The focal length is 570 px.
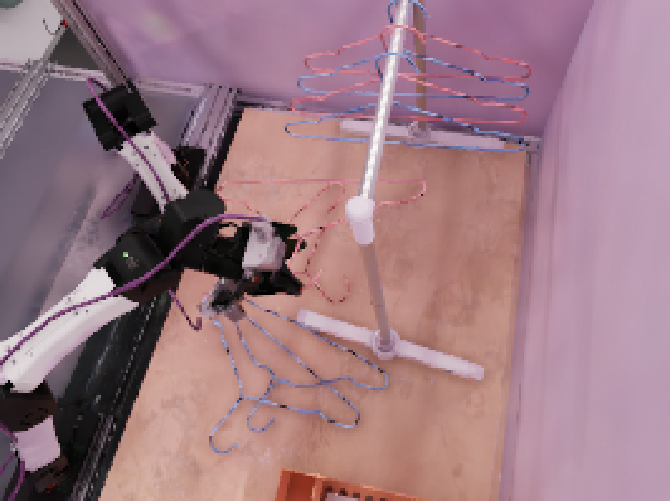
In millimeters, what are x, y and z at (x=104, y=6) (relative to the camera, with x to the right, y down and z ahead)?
(-523, -557, 1250)

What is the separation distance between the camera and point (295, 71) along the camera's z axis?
1.314m

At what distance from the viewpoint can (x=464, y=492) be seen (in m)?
1.054

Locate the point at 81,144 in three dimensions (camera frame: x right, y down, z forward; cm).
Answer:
(-63.4, -27.0, 142.3)

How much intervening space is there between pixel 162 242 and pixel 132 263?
53 mm

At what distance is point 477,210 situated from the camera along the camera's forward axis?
4.087 ft

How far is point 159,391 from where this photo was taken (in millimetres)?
1180

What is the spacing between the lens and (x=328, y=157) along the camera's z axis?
1336mm

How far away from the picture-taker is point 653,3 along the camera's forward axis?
0.602 metres

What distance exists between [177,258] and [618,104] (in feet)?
1.982

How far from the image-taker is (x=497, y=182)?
49.78 inches

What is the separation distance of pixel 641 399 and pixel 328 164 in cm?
93.5

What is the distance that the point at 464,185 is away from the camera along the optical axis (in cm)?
127.1

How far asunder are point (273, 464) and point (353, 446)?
0.153 m

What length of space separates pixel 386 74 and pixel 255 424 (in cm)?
72.7

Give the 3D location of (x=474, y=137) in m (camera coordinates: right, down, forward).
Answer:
(0.325, -0.266, 1.292)

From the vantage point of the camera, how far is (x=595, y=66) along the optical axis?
33.40 inches

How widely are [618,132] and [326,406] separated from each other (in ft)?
2.397
